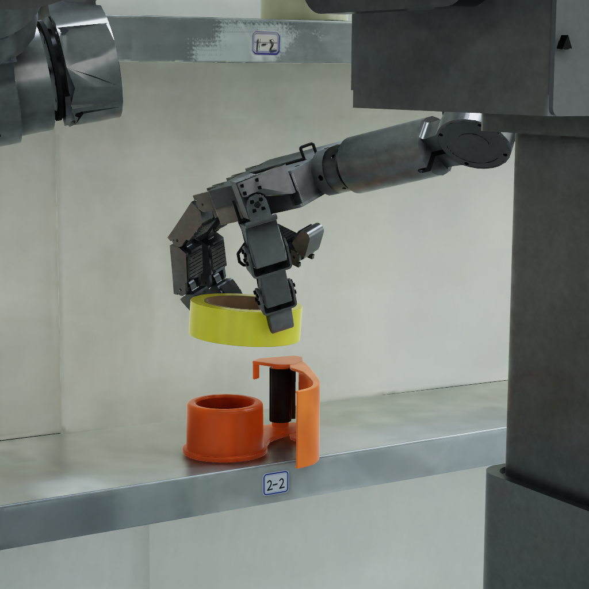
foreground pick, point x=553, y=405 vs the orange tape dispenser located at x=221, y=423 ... point x=553, y=405
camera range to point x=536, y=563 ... 2.8 ft
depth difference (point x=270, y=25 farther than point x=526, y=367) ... 1.3 ft
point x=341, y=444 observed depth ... 4.5 ft
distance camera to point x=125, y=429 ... 4.7 ft
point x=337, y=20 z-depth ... 4.2 ft
